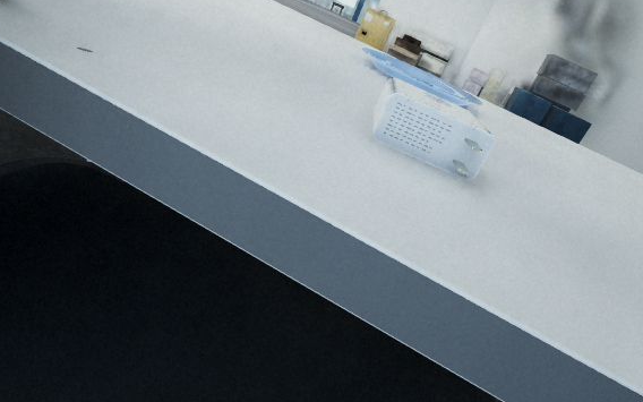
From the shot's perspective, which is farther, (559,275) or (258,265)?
(258,265)

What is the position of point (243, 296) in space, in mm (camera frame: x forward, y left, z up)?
(327, 58, -71)

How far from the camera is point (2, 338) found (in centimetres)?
23.5

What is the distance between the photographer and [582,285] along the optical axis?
150 mm

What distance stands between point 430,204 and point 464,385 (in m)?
0.238

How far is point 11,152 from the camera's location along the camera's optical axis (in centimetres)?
133.2

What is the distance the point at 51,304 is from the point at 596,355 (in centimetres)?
28.0

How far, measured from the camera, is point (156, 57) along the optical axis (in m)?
0.188

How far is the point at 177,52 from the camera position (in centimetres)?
20.8

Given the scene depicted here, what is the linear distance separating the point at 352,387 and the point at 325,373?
2.1 centimetres

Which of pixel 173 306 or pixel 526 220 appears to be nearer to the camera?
pixel 526 220

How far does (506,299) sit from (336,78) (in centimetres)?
25.0

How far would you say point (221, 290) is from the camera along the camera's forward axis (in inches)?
12.72

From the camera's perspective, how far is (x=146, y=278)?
0.306m

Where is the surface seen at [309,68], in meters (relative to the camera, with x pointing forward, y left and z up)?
(0.319, 0.008, 0.107)

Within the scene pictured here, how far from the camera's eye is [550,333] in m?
0.112

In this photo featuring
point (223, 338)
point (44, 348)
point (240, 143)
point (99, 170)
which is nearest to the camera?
point (240, 143)
